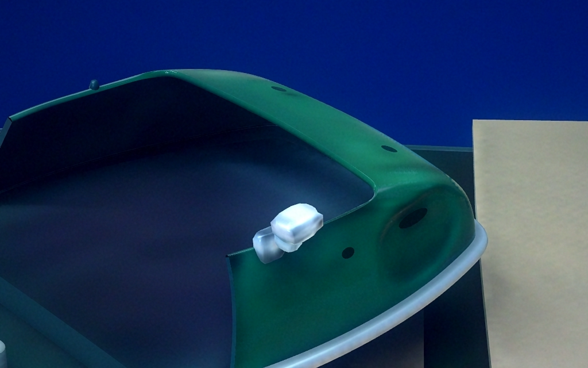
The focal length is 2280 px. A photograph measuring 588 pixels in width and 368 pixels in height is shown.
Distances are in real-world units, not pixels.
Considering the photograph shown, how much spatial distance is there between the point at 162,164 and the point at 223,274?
0.076 meters

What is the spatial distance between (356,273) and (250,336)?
0.135ft

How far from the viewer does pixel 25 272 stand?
69.0 centimetres

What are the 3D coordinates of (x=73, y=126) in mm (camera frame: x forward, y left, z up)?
(736, 71, 19)

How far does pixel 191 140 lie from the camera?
2.523 ft

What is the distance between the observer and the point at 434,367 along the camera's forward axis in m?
0.716

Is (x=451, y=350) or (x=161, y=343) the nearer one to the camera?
(x=161, y=343)

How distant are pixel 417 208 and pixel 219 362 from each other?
0.081m

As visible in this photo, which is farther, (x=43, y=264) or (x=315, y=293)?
(x=43, y=264)

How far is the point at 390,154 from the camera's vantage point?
0.704 meters

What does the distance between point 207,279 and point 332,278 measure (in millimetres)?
51

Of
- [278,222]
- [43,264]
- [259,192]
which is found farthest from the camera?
[259,192]

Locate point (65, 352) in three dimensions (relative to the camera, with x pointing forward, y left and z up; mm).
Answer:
(662, 66, -49)

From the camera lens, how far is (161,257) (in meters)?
0.702

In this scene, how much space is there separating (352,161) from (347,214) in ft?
0.102

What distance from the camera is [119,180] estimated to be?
747mm

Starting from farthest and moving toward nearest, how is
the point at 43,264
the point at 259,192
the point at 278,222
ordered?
the point at 259,192, the point at 43,264, the point at 278,222

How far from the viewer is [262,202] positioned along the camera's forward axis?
0.738 m

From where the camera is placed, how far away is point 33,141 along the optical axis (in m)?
0.728

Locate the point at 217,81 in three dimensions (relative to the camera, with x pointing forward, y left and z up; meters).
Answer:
(0.736, 0.025, 0.033)

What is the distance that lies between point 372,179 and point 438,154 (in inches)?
6.50

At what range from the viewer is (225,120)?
77.2 centimetres

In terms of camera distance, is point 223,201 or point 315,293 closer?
point 315,293
